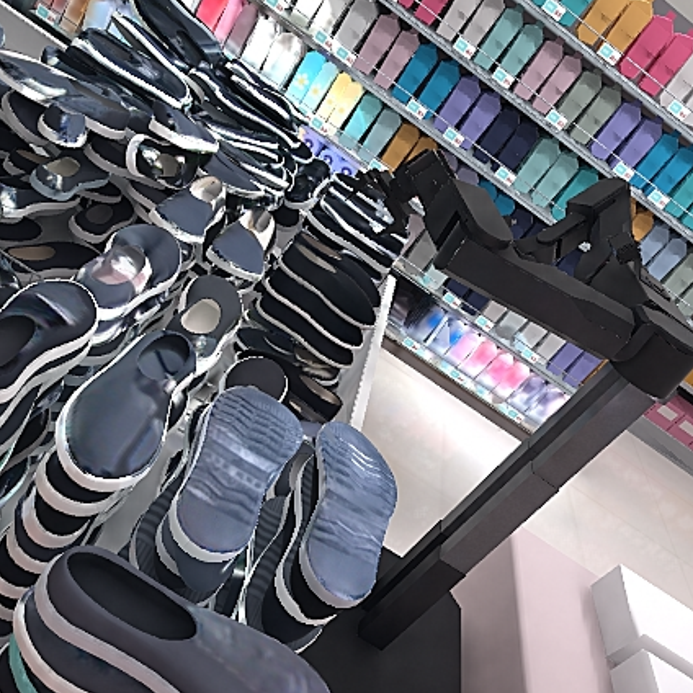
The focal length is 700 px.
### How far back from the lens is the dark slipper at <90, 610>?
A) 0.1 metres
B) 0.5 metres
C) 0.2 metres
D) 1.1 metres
B

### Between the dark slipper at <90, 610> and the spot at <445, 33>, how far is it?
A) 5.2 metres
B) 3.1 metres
B

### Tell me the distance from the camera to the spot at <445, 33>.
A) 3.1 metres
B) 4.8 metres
A

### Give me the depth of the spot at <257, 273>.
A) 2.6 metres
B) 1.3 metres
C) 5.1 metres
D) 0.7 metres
B

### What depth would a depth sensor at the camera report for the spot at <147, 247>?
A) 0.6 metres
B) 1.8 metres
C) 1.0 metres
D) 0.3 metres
C

